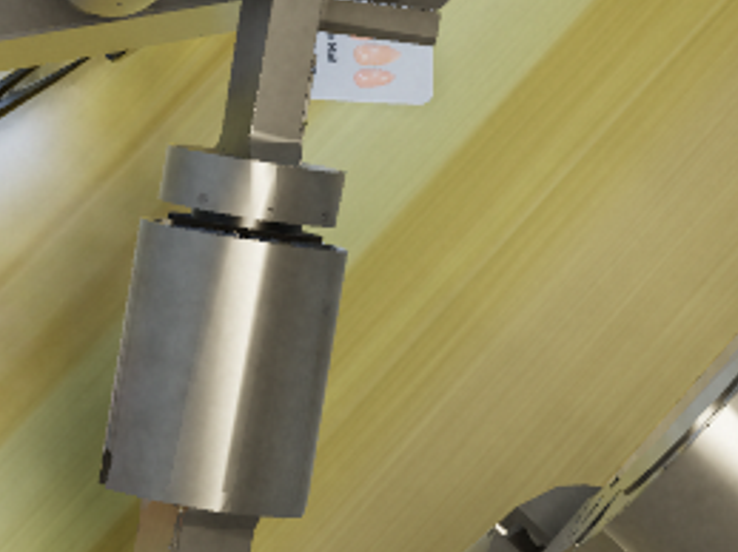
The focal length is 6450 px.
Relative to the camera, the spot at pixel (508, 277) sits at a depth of eight feet.
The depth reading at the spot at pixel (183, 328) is seven feet.
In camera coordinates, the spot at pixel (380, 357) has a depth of eight feet.
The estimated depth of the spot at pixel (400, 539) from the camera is eight feet.
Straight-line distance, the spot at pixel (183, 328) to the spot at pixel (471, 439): one foot.
